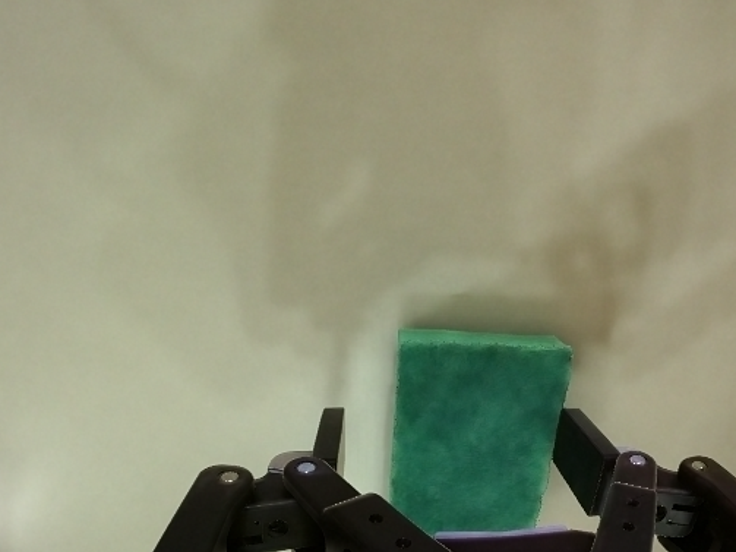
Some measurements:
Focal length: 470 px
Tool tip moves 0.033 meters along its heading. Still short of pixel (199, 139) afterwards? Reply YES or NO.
NO
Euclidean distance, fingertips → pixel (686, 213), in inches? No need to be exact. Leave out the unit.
5
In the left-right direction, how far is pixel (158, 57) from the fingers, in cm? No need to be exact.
11 left
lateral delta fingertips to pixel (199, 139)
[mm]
91 left
